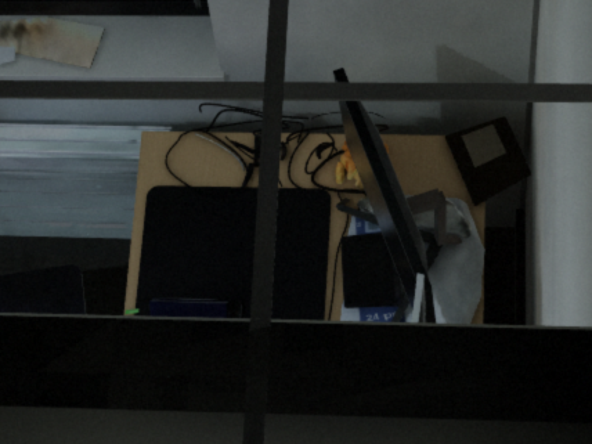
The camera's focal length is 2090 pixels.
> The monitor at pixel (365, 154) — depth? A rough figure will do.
approximately 4.1 meters
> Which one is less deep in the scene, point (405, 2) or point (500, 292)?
point (405, 2)
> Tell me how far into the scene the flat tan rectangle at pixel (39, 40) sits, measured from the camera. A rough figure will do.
approximately 4.7 meters
